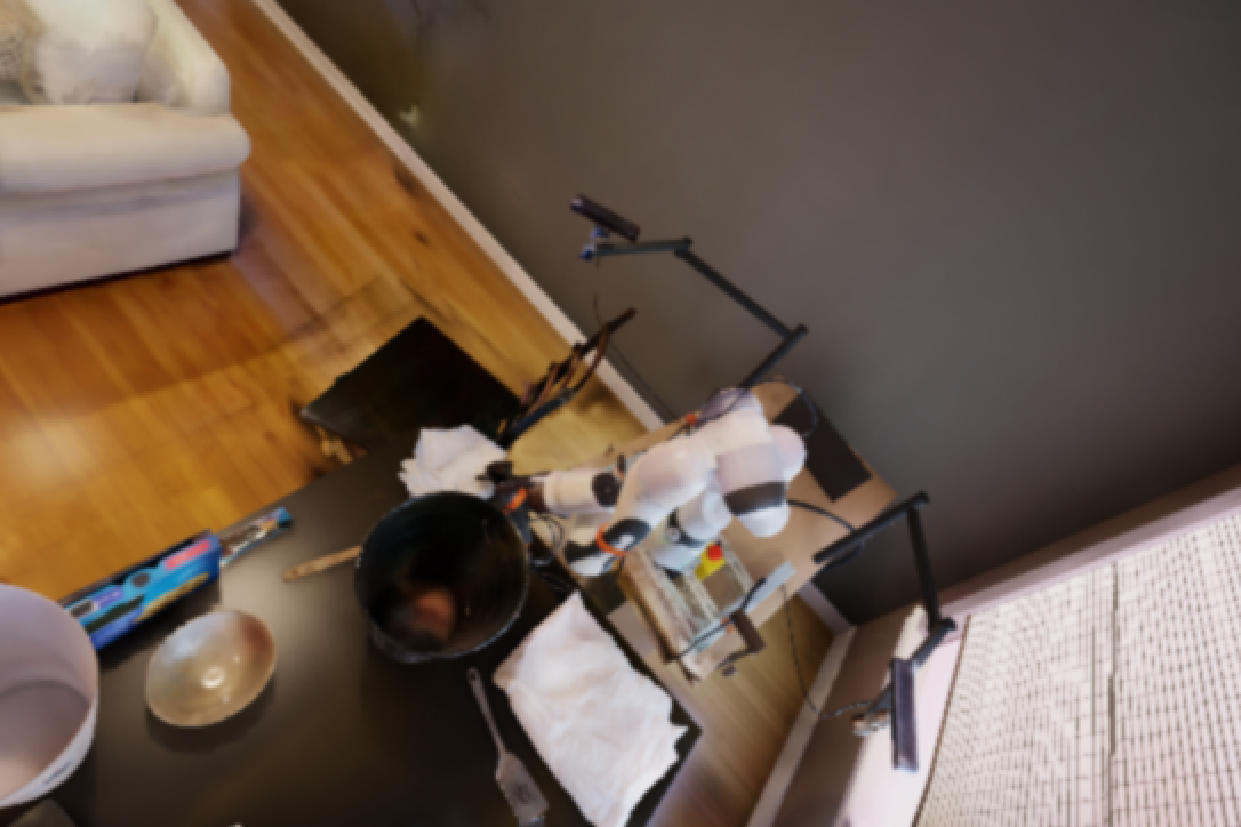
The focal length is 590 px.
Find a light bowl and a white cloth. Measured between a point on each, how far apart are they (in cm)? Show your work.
Light bowl: pixel (209, 647), depth ≈ 97.6 cm
White cloth: pixel (549, 695), depth ≈ 117.9 cm
Offset in the image plane ≈ 56.3 cm
Depth offset = 117.9 - 97.6 = 20.3 cm
Straight-line distance = √(offset in the image plane² + depth offset²) = √(56.3² + 20.3²) = 59.8 cm
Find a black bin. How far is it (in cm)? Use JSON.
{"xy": [423, 558], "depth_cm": 117.5}
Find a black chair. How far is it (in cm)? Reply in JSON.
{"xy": [462, 391], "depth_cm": 188.7}
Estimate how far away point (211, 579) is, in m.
1.026
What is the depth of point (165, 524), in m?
1.672
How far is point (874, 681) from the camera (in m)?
2.079
